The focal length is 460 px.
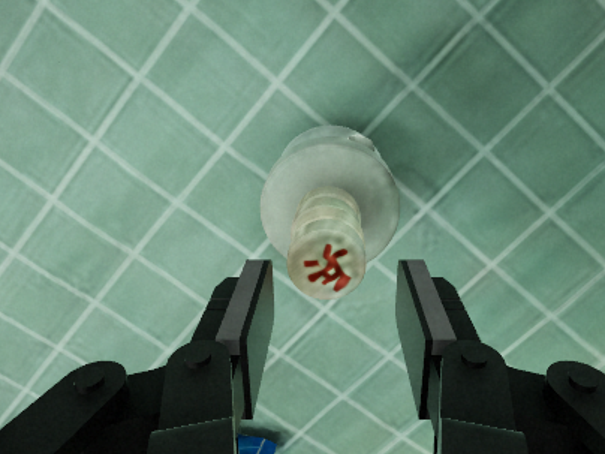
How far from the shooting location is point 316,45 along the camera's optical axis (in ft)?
0.648

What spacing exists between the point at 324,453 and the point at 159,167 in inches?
8.01

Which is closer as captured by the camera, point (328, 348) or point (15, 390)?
point (328, 348)

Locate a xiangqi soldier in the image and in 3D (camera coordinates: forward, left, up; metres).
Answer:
(319, 262), at (0.145, -0.006, -0.011)

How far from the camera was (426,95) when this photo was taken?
0.668 ft

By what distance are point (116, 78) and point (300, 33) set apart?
0.281ft

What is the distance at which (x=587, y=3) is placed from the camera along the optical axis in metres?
0.182

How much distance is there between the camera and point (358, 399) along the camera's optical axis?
0.284 metres

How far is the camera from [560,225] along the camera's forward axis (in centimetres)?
22.7

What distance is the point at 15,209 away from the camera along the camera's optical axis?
242 millimetres

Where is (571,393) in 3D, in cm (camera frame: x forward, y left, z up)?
(8.3, -4.8, -2.9)

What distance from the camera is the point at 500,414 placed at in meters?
0.079

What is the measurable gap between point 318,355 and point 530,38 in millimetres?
196

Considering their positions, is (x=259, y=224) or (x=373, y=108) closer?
(x=373, y=108)

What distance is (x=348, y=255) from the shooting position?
0.143m

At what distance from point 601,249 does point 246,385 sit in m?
0.209

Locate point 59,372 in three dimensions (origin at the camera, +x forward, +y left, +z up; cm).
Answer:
(28.7, 13.9, -8.2)

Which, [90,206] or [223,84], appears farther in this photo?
[90,206]
